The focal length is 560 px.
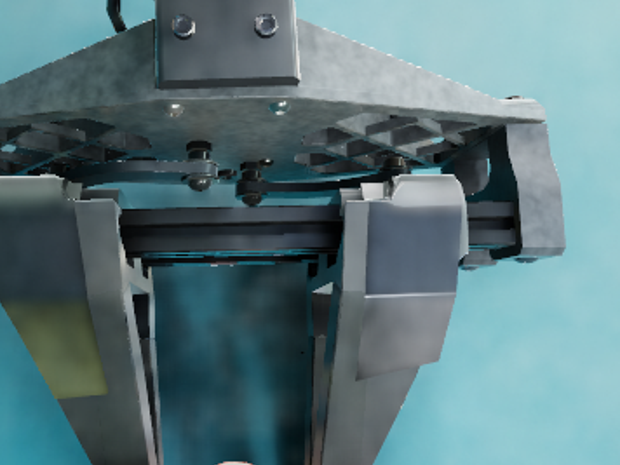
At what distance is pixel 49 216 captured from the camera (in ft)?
0.358

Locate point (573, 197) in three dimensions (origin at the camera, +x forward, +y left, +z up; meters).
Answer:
(0.213, -0.093, 0.012)

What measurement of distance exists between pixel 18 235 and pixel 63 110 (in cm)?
2.8

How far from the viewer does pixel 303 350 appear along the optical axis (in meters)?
0.173

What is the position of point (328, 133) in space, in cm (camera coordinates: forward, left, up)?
(14.8, -0.4, 2.6)

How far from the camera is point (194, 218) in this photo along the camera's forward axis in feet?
0.407

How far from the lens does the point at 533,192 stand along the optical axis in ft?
0.439

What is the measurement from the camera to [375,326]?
0.119 metres

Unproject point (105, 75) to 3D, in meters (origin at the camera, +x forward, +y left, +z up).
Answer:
(0.114, 0.043, 0.033)

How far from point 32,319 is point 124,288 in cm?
1.9

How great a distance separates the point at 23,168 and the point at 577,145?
0.196 metres

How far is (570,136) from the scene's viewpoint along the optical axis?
0.228 meters

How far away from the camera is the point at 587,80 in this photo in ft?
0.801

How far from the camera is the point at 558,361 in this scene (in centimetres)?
18.1

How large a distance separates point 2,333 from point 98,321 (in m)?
0.077

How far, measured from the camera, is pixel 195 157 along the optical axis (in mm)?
134

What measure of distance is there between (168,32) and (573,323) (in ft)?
0.500

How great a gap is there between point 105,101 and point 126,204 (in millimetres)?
27
